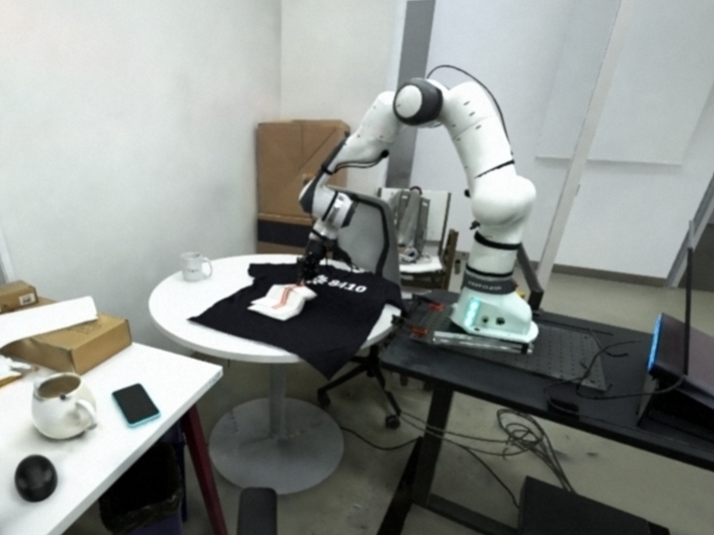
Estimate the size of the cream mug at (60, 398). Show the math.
Real span ≈ 13.0 cm
Edges: (53, 375), (72, 435)
Span in the image = √((72 - 53)² + (435 - 375)²) = 63 px
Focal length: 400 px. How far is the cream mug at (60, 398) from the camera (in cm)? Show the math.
Distance from the camera = focal length × real span / span in the image = 400 × 13.0 / 63 = 82.5 cm
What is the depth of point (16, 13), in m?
1.15
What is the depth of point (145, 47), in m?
1.59
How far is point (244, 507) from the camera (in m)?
0.73
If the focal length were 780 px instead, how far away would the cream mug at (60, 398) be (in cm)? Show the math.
Distance from the camera = focal length × real span / span in the image = 780 × 13.0 / 63 = 161.0 cm
